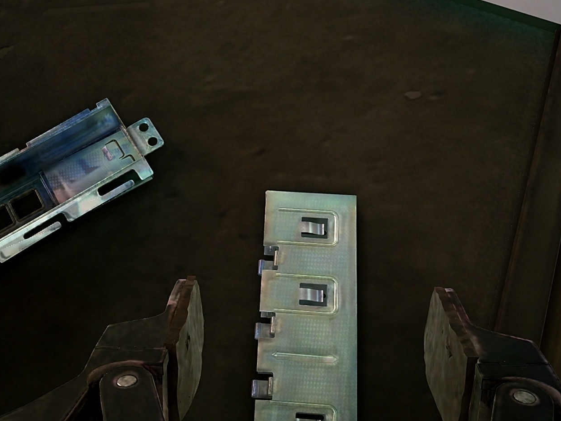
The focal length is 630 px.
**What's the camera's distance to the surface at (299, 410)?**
It's 19.1 cm away.

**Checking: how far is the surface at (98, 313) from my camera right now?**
21.6 cm, roughly.

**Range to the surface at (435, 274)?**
Approximately 22.2 cm.

